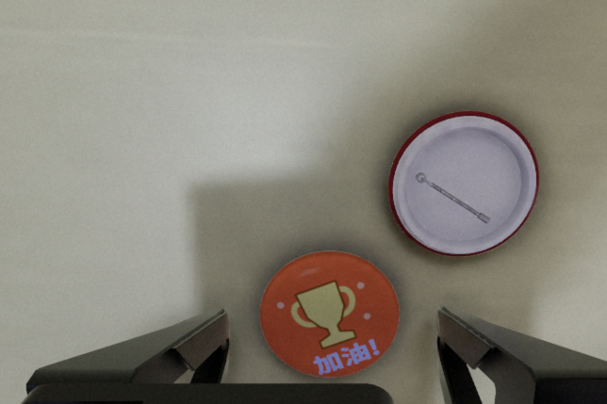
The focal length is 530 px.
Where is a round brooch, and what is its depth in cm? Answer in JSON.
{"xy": [491, 176], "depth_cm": 17.7}
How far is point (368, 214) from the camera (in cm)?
18.6
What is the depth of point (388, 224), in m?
0.187
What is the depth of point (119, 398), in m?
0.097
